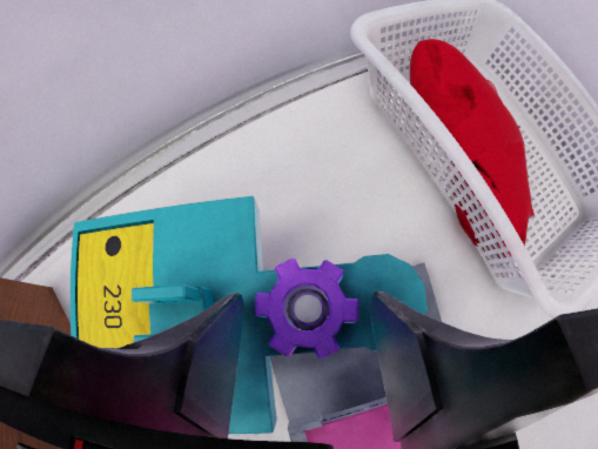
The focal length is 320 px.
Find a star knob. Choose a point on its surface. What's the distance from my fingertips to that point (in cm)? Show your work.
Where the fingertips would meet: at (307, 290), depth ≈ 14.3 cm
Star knob: at (287, 273), depth ≈ 14.6 cm
Ahead = object depth - fingertip depth = 14.6 - 14.3 = 0.3 cm
Right of the fingertips ≈ -0.9 cm
Down from the fingertips ≈ -0.8 cm
Straight-line distance = √(ahead² + right² + down²) = √(0.3² + (-0.9)² + (-0.8)²) = 1.2 cm
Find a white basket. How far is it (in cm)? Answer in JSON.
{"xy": [489, 27], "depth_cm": 30.8}
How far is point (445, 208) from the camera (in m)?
0.323
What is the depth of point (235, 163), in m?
0.330
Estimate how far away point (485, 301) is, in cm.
30.4
